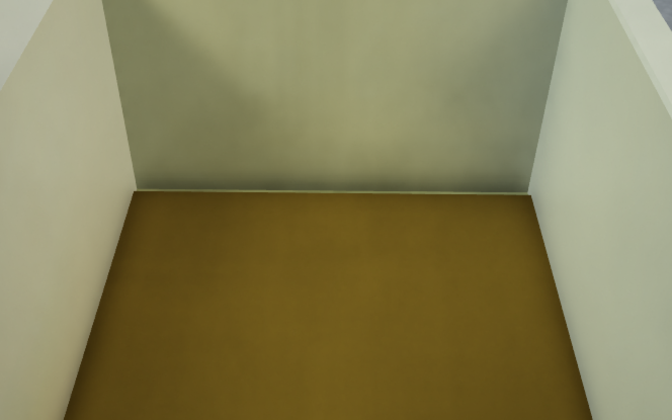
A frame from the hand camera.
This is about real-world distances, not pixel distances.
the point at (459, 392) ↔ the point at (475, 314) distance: 3.1 centimeters
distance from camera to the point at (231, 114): 29.1 centimeters
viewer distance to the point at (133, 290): 26.9 centimeters
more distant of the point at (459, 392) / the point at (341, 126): The point at (341, 126)
